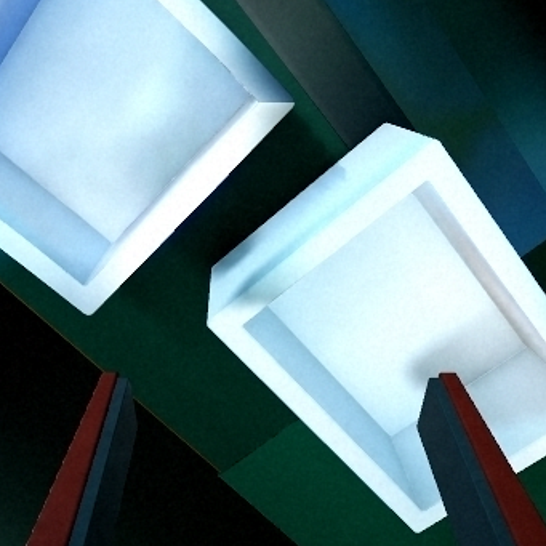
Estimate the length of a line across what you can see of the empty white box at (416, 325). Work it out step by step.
Physical size: about 18.8 cm
Endpoints: (293, 411), (518, 255)
Size in pixels = sqrt((518 - 293)^2 + (411 - 255)^2) = 274 px
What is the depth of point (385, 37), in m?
0.400
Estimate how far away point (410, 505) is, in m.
0.431
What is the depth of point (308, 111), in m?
0.418
